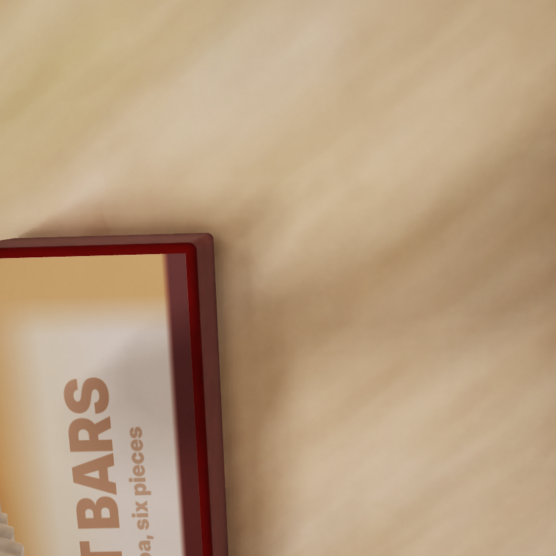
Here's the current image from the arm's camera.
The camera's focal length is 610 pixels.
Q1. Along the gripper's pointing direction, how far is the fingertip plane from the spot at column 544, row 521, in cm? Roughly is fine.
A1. 8 cm.

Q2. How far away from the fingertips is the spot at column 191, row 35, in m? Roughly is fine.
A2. 0.13 m.

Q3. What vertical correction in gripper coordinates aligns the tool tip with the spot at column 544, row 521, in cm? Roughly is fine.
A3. Down 4 cm.

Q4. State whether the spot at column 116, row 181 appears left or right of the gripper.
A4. Left.

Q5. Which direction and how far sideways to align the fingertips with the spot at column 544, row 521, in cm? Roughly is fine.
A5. Right 8 cm.

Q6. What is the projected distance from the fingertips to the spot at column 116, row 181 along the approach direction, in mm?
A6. 79 mm.

